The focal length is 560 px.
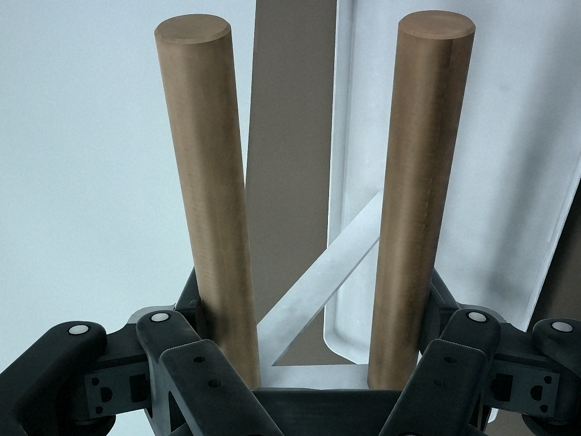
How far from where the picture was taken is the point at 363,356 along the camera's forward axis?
13.41 inches

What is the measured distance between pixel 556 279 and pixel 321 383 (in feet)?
0.496

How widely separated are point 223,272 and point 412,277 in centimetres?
4.9

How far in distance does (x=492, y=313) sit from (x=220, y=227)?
77 millimetres

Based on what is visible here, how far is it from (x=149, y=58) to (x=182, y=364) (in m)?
0.284

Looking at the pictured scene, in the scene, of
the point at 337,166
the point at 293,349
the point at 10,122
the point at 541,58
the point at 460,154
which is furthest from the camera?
the point at 10,122

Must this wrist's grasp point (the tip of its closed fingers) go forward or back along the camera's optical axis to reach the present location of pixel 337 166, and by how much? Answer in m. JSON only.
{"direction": "forward", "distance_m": 0.085}

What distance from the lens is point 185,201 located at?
0.132m

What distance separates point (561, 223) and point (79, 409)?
0.184 m

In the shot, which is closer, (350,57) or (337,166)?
(350,57)

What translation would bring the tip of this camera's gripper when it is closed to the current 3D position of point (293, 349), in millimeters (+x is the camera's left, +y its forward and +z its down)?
(6, 228, 76)

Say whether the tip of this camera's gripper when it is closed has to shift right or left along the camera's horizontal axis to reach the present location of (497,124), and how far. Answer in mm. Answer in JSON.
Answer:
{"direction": "right", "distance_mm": 75}

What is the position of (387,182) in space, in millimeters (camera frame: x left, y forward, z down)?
(-23, 133, -8)

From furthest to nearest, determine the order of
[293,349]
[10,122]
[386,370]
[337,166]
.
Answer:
[10,122] → [293,349] → [337,166] → [386,370]

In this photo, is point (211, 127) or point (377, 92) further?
point (377, 92)

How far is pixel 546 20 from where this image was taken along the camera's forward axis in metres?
0.196

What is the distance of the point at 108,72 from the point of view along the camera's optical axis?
382mm

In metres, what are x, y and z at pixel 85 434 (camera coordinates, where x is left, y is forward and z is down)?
(0.048, 0.131, 0.050)

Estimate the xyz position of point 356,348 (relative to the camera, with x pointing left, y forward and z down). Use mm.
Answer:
(-41, 345, 80)

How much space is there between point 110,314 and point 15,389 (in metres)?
0.468

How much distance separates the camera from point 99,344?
0.129 meters

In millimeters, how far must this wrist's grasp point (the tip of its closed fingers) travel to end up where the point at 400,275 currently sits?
50

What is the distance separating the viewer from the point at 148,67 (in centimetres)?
35.9

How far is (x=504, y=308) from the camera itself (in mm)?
270

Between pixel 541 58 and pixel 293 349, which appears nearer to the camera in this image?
pixel 541 58

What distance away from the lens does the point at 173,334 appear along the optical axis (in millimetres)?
129

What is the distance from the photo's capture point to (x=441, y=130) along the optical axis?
0.388 ft
